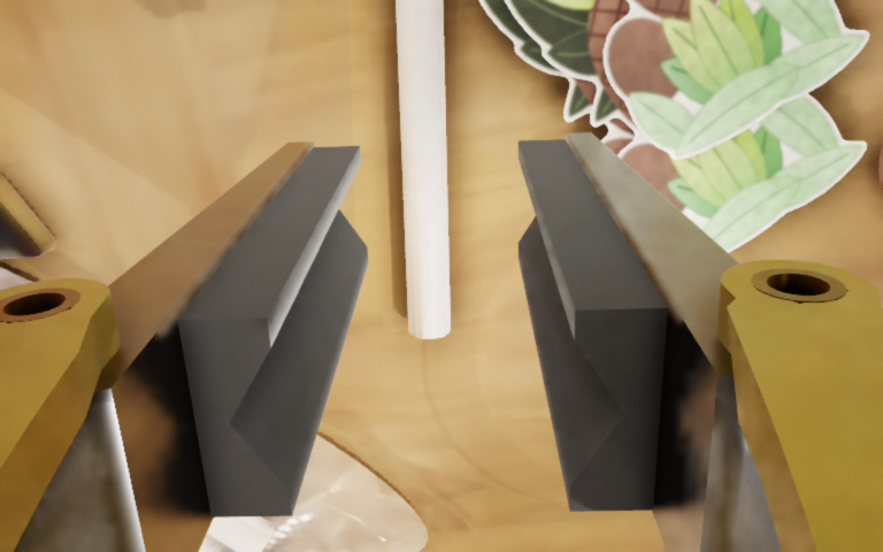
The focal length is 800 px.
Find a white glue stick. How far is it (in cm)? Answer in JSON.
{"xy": [424, 50], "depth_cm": 18.3}
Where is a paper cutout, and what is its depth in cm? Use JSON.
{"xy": [575, 100], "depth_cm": 18.9}
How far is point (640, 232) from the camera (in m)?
0.08
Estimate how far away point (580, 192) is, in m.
0.10
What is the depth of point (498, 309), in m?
0.21
